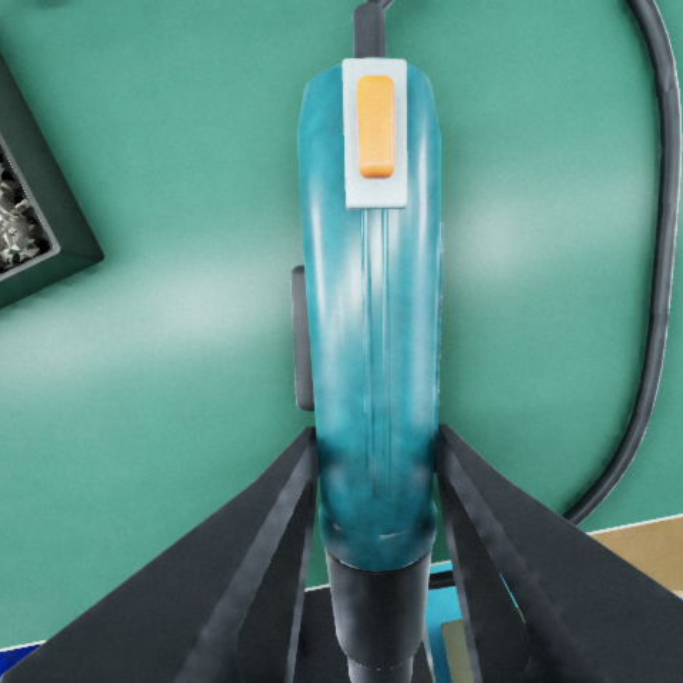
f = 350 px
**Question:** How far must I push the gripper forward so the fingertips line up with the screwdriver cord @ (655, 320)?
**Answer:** 0.024m

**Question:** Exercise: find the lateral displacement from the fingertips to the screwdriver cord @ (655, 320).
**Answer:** Right 0.094m

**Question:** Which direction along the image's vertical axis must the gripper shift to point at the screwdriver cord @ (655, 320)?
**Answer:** Up

